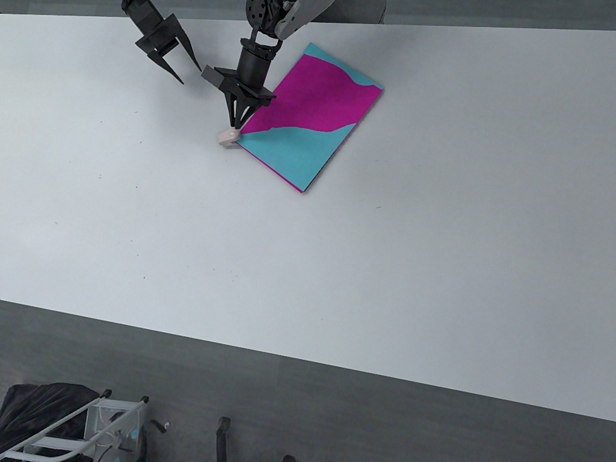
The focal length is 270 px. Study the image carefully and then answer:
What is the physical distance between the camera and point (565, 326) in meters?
0.53

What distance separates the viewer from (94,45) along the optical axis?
2.394 feet

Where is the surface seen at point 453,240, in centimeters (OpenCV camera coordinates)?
(31.2, 2.1, 57.0)

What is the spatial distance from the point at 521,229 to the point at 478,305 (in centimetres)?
18.3

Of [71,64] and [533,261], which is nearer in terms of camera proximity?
[533,261]

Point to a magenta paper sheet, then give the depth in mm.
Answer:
(337, 106), 624 mm

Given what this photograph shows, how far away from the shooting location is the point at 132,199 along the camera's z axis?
0.67 meters

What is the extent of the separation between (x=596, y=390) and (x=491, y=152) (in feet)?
1.67

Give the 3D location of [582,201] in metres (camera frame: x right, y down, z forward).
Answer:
(0.565, -0.061, 0.547)

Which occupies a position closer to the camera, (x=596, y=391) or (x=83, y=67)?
(x=596, y=391)

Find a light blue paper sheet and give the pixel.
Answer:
(285,151)

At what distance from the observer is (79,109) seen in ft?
2.35

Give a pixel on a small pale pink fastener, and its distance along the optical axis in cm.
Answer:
(227, 137), 61.8 cm

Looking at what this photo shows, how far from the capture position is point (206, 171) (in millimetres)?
654

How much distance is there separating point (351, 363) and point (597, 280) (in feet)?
1.72

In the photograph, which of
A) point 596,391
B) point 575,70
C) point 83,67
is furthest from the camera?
point 83,67

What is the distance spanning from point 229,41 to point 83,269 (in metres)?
0.69

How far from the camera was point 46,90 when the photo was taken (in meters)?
0.73

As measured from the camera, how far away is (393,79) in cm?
62.0

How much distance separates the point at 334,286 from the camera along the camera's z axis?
0.59 metres
